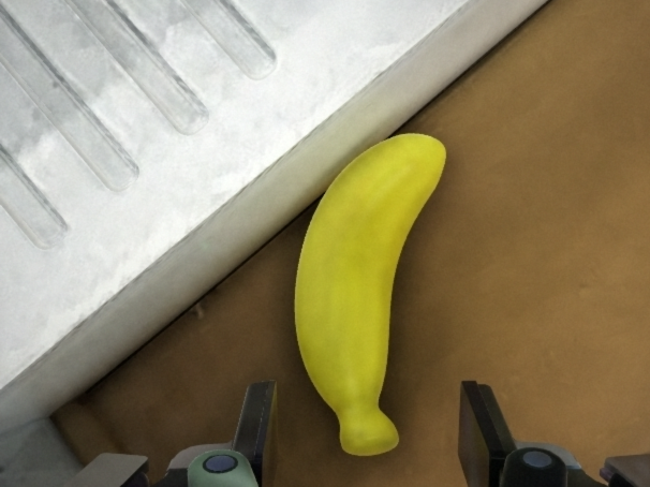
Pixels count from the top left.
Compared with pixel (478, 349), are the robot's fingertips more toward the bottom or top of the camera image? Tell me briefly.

The robot's fingertips are closer to the bottom edge than pixel (478, 349).

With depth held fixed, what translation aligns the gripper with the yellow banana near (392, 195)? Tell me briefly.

Approximately 8 millimetres to the right and 52 millimetres up.

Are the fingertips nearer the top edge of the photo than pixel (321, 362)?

No.

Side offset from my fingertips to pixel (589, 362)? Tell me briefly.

About 71 millimetres to the right.

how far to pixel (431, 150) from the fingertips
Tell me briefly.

Around 82 millimetres to pixel (431, 150).

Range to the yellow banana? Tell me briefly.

222 millimetres, roughly.

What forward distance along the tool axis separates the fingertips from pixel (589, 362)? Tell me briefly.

42 millimetres more.

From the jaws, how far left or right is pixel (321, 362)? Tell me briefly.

About 13 millimetres to the left, I think.

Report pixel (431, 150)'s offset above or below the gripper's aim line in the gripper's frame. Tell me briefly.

The gripper should go 65 millimetres up.

